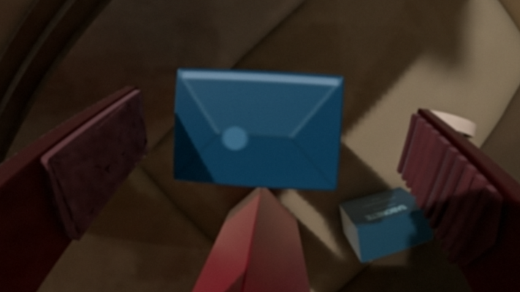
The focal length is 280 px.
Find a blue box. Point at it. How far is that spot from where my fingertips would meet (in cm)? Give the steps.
Where the fingertips would meet: at (276, 132), depth ≈ 8.3 cm
Blue box: at (248, 137), depth ≈ 9.1 cm
Ahead = object depth − fingertip depth = 9.1 − 8.3 = 0.8 cm
Right of the fingertips ≈ -0.9 cm
Down from the fingertips ≈ 0.2 cm
Distance = √(ahead² + right² + down²) = √(0.8² + (-0.9)² + 0.2²) = 1.2 cm
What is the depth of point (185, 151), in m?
0.092
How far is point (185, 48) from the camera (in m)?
0.182
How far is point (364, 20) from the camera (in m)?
0.268
